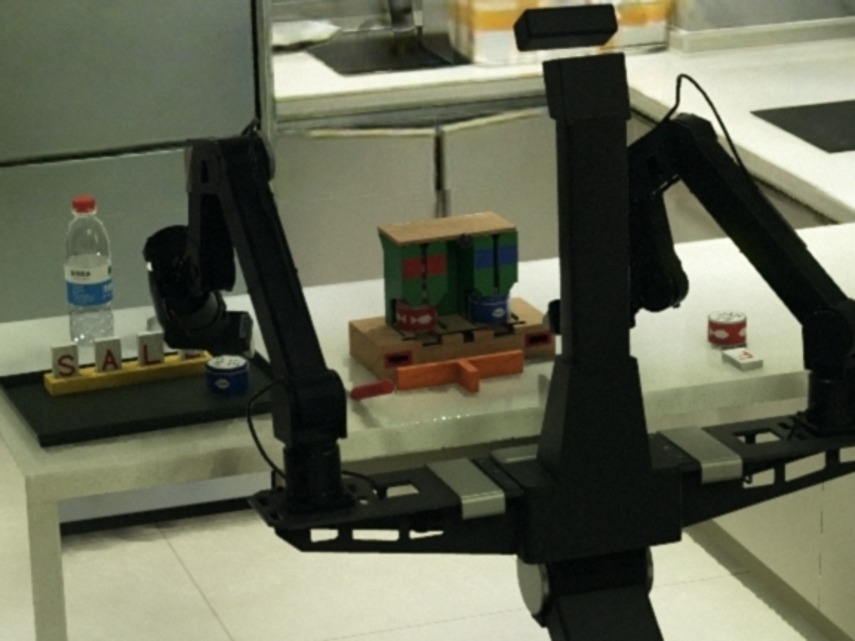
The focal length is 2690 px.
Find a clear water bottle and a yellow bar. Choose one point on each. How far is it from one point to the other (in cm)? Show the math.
Clear water bottle: at (91, 247), depth ≈ 369.6 cm
Yellow bar: at (128, 378), depth ≈ 358.8 cm
Gap across the image ≈ 19.2 cm
Depth gap = 369.6 - 358.8 = 10.8 cm
Straight-line distance = sqrt(gap across the image^2 + depth gap^2) = sqrt(19.2^2 + 10.8^2) = 22.0 cm
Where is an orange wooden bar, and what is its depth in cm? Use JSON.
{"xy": [498, 364], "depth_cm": 360.7}
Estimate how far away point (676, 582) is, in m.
5.050
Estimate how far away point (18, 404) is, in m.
3.525
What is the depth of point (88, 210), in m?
3.693
